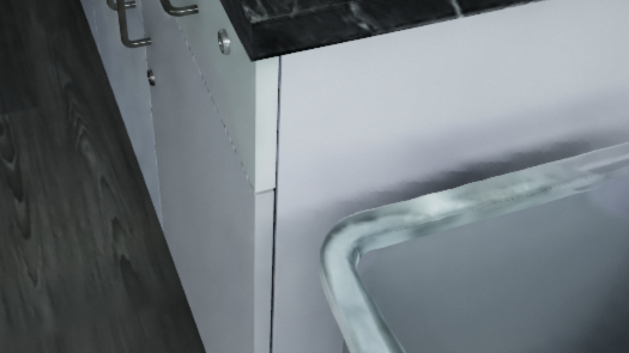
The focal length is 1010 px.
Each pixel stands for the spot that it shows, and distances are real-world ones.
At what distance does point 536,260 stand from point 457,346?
12.3cm

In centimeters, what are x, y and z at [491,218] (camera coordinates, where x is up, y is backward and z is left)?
(-3.5, -84.4, -14.8)

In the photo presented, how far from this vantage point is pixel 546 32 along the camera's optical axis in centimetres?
87.1

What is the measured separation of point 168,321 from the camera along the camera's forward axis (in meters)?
1.572

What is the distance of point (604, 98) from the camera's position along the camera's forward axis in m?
0.970

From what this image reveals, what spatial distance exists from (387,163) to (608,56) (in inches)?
8.81

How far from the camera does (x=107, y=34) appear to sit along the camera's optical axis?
1.660 metres

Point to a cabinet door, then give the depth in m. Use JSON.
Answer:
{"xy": [199, 187], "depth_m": 1.152}

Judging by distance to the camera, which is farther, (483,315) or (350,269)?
(483,315)

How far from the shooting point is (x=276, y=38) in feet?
2.417

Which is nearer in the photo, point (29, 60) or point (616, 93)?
point (616, 93)

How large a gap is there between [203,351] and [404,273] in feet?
2.458

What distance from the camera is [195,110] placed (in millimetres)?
1062

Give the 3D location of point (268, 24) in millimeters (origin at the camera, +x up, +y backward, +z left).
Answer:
(109, -724, 33)

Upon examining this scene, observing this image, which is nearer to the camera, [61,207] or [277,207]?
[277,207]

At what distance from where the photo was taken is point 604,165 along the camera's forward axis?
0.868 metres

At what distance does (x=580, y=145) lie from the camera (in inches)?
39.80

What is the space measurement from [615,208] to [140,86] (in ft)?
2.452
